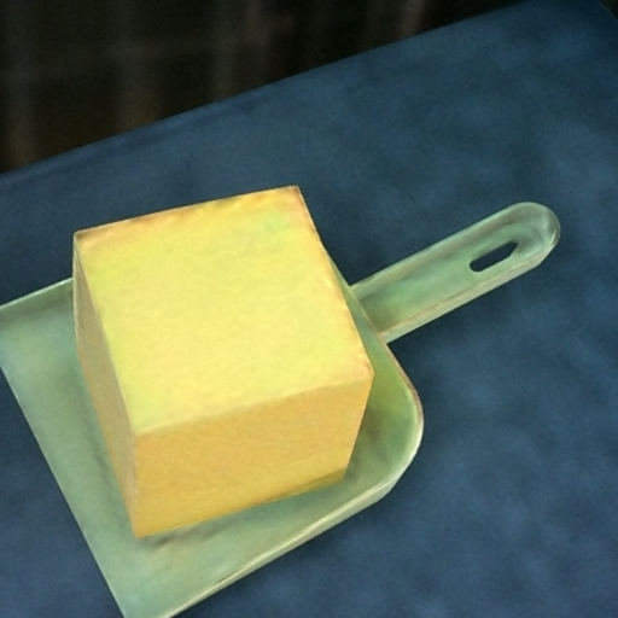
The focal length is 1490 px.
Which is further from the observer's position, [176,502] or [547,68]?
[547,68]

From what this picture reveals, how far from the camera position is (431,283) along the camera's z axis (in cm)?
49.7

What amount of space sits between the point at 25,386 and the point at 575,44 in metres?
0.263

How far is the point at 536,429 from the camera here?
49.7cm

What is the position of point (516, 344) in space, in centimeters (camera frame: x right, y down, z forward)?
(7.1, 1.2, 51.5)

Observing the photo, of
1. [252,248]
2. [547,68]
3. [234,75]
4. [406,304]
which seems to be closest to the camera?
[252,248]

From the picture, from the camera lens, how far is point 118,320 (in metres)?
0.420

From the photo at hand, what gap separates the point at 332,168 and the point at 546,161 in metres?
0.082

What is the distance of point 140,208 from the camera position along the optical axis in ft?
1.739

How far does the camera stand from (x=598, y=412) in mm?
503

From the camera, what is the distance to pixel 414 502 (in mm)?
478

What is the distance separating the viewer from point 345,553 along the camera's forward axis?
0.465 meters

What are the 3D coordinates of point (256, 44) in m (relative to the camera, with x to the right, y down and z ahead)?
(-0.022, -0.110, 0.620)

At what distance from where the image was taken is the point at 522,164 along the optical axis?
0.559 m

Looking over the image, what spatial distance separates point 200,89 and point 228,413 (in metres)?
0.258

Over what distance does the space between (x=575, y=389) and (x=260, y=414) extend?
138mm

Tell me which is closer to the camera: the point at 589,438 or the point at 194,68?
the point at 589,438

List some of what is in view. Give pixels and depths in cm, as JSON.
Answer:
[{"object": "yellow sponge block", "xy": [237, 289], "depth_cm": 43.0}]
